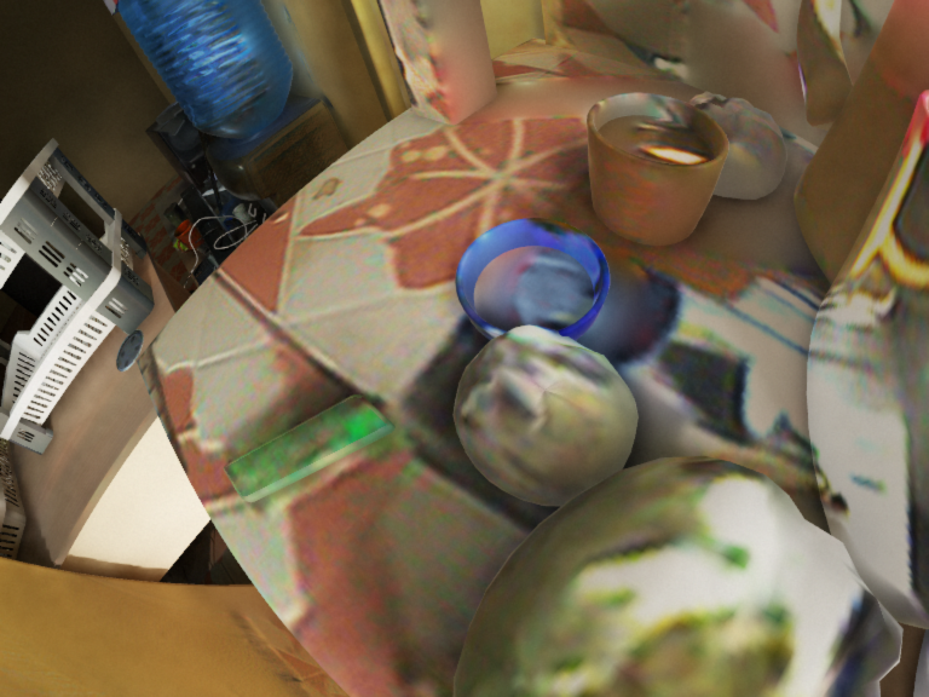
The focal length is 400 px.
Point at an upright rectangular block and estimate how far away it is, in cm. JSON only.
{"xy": [423, 29], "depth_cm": 19.8}
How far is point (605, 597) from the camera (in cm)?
6.7
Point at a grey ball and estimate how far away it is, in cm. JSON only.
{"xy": [548, 433], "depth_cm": 13.0}
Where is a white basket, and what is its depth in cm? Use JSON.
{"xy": [61, 180], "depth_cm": 38.7}
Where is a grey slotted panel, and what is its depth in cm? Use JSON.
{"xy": [51, 217], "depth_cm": 30.1}
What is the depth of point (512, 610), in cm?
8.9
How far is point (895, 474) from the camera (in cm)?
6.9
